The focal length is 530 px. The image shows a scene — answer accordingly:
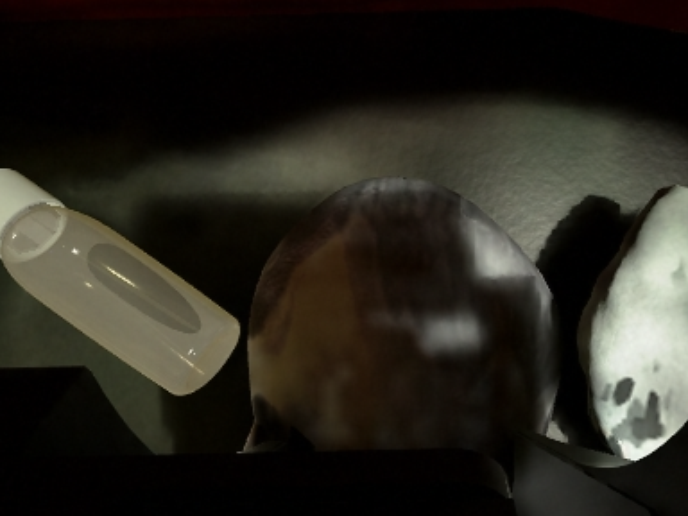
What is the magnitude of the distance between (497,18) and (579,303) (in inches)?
3.96

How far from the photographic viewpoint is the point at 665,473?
64 millimetres

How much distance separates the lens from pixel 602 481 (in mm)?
83

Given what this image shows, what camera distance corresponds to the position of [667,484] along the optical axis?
0.064 metres

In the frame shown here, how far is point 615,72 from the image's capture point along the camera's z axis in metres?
0.165

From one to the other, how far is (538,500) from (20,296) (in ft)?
0.604

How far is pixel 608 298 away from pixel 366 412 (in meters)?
0.061

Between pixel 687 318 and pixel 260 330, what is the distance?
0.098 meters

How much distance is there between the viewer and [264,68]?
0.190m

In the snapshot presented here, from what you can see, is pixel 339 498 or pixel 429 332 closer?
pixel 339 498

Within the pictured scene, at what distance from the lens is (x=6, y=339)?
0.204 m

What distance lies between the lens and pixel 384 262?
13.7cm

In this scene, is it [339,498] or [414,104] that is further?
[414,104]

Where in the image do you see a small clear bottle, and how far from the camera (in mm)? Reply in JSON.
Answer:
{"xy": [76, 283], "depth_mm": 160}

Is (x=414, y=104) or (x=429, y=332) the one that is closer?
(x=429, y=332)

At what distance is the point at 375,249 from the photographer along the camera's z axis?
0.455 feet

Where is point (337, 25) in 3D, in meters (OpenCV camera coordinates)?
(-0.001, -0.083, 0.187)

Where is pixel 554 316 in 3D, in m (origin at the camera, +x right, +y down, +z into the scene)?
(0.060, 0.016, 0.144)
